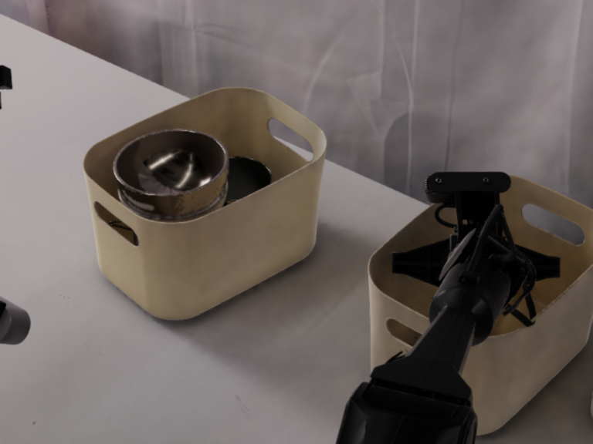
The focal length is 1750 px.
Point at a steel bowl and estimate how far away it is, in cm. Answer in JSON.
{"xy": [188, 187], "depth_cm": 185.9}
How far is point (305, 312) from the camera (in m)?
1.869
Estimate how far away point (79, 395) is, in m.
1.762
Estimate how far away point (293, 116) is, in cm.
191.9
